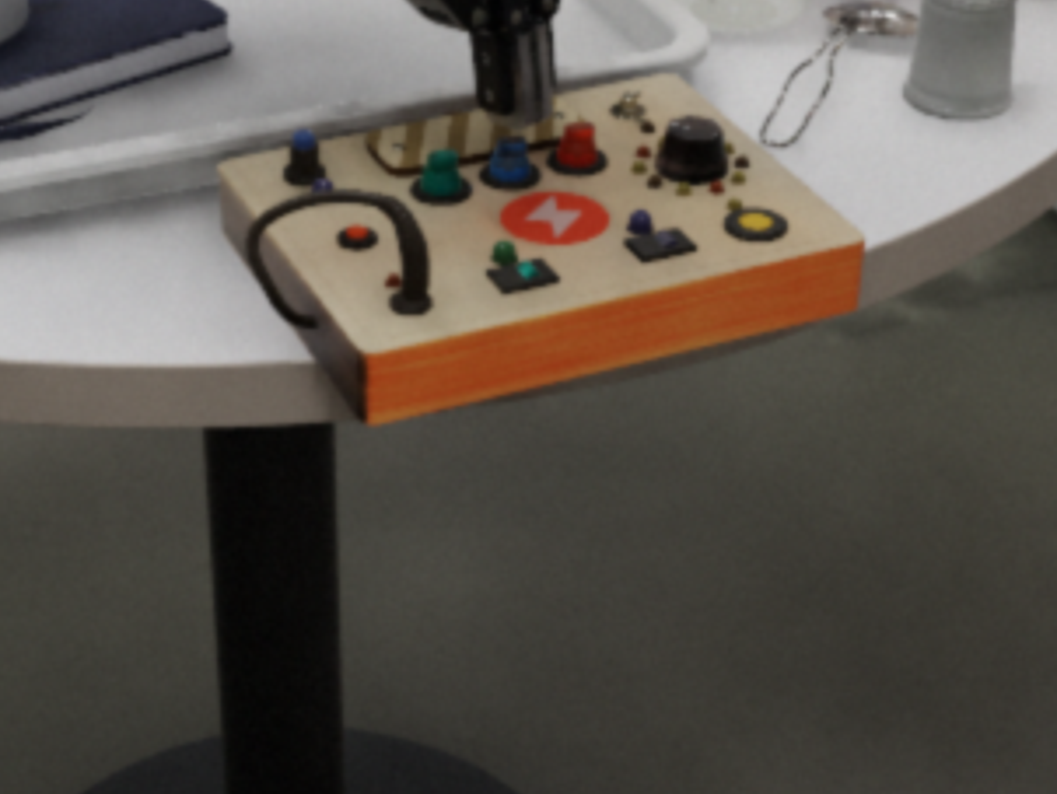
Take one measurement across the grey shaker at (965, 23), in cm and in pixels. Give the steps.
Real size ≈ 3.9 cm
Endpoints: (917, 22), (1014, 25)
Size in pixels = √((1014 - 917)² + (25 - 22)²) = 97 px
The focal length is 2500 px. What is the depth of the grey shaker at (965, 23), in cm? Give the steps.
Distance = focal length · real size / size in pixels = 2500 · 3.9 / 97 = 100.5 cm
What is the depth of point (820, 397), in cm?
219.3
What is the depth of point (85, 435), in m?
2.150
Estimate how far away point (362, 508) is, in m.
2.056
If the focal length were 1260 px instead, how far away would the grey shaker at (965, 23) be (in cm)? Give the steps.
Distance = focal length · real size / size in pixels = 1260 · 3.9 / 97 = 50.7 cm
